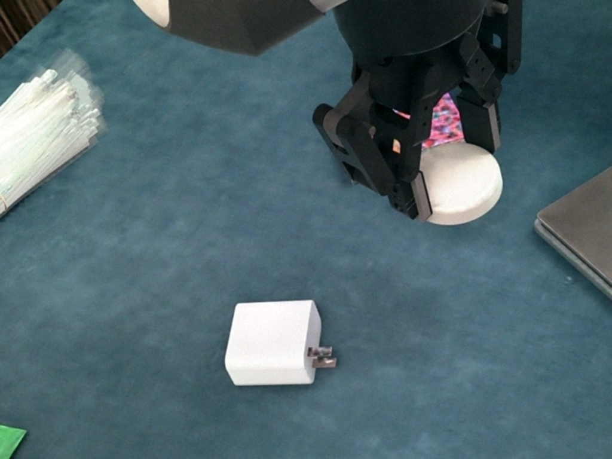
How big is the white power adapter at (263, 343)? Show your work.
Real span ≈ 5.9 cm
Endpoints: (227, 345), (319, 341)
Span in pixels = sqrt((319 - 227)^2 + (345 - 341)^2) = 92 px
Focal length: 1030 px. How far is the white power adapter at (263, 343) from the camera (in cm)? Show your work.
Distance from the camera = focal length * real span / span in pixels = 1030 * 5.9 / 92 = 66.1 cm
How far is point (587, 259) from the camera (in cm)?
63.5
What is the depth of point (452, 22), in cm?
46.6
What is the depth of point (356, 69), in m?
0.498
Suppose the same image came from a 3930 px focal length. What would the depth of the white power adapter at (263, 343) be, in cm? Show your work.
Distance from the camera = focal length * real span / span in pixels = 3930 * 5.9 / 92 = 252.0 cm
